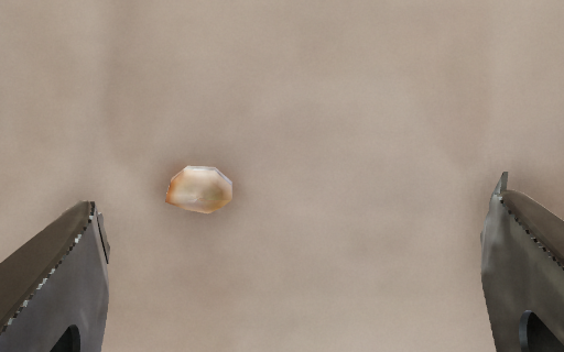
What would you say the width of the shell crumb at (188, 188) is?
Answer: That'd be about 1.1cm.
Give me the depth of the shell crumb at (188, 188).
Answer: Somewhere near 10.7cm.
